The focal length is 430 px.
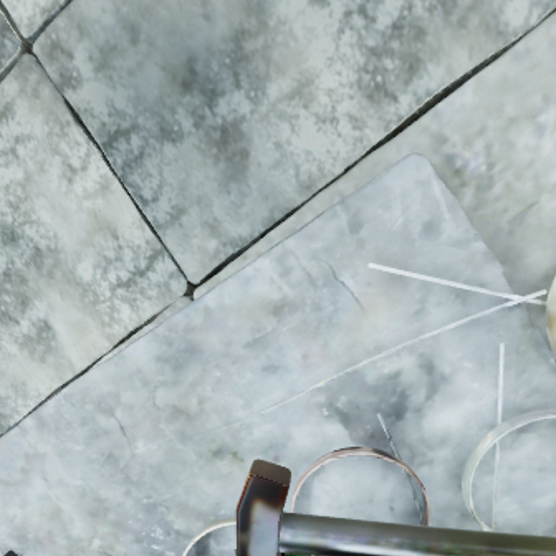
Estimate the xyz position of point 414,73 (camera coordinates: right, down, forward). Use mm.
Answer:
(48, -65, 197)

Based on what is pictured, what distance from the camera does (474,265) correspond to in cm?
17.9

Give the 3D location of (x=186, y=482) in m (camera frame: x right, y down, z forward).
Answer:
(-0.046, 0.101, 0.183)

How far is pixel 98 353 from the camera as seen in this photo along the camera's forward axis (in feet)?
0.66

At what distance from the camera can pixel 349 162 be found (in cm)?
19.8

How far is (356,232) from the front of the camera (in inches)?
7.20

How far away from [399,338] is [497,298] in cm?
3.8

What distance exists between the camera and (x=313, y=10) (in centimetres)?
20.1

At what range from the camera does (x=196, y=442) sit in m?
0.18

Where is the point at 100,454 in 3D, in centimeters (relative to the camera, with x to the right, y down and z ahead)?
(-8.9, 8.9, 18.6)

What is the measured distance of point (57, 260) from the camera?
0.20 metres

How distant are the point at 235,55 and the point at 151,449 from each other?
16.6 cm

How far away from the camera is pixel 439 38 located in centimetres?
19.7

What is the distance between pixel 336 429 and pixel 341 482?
0.086ft

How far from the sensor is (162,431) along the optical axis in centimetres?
18.5
